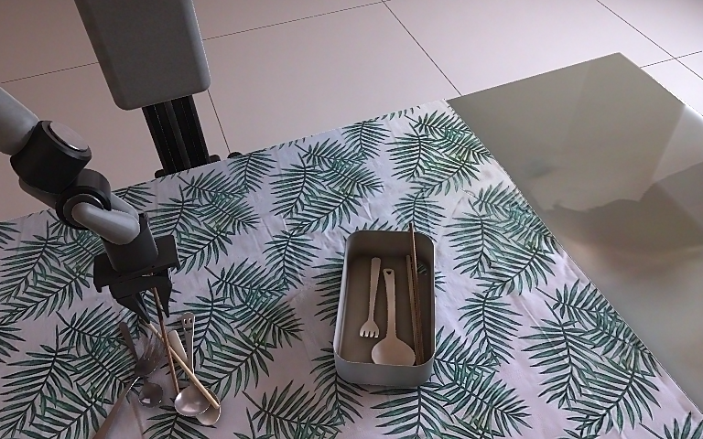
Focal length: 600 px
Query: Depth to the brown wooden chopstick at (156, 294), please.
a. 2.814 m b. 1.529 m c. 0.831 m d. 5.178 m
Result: c
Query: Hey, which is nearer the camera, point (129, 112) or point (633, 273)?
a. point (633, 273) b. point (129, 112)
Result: a
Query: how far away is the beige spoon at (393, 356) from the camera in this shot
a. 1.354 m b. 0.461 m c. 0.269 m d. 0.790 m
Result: d
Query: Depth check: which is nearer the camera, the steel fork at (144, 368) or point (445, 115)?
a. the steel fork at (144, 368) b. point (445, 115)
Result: a
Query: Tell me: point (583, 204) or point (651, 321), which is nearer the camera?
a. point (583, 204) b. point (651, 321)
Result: b
